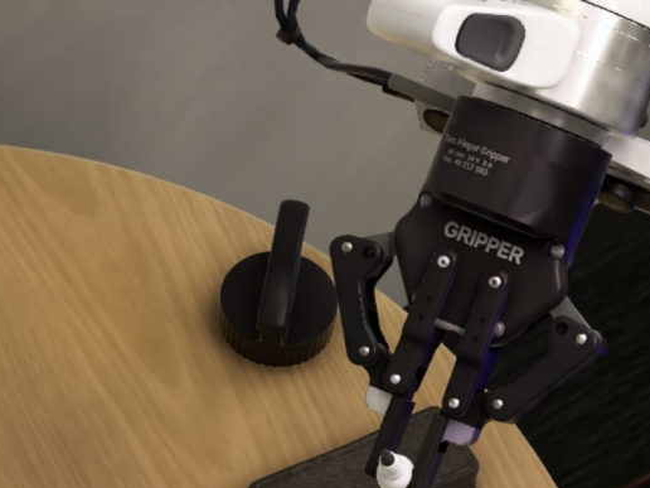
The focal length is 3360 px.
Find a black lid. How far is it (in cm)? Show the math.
Location: (268, 317)
Edges: (217, 306), (324, 271)
Apparent span = sqrt((324 - 217)^2 + (306 - 271)^2) = 113 px
Real span: about 6.7 cm
Depth = focal length * real span / apparent span = 3360 * 6.7 / 113 = 199.2 cm
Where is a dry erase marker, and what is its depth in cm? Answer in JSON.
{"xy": [394, 468], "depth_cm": 148.8}
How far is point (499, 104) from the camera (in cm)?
148.8
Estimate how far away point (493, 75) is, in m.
1.460
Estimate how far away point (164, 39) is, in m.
2.235
